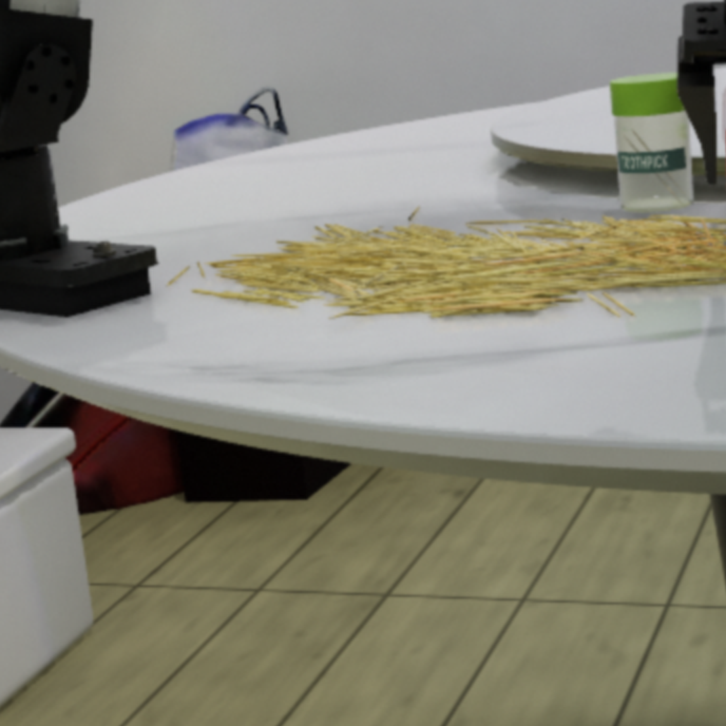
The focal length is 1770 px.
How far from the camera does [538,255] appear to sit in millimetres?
1018

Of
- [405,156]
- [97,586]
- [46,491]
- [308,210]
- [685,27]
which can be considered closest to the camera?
[685,27]

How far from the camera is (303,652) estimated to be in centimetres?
243.6

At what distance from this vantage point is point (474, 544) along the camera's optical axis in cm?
279.6

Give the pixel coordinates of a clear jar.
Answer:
(660, 141)

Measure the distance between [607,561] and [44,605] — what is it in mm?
841

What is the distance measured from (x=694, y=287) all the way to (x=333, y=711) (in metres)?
1.440

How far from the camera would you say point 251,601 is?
2.644 metres

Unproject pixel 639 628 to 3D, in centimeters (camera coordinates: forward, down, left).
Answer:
(241.3, 35.9, -37.4)

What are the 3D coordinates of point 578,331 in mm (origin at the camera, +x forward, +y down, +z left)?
(832, -15, -101)

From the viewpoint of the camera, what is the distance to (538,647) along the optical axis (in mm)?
2382

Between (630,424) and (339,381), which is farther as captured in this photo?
(339,381)

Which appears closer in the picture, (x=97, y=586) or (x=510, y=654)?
(x=510, y=654)

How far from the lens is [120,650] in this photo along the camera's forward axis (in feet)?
8.212

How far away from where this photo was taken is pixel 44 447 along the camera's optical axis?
8.019 ft

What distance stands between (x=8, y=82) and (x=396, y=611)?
1647 mm

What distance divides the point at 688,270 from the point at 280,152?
79.4 cm

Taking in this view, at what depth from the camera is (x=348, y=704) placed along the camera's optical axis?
2.261 meters
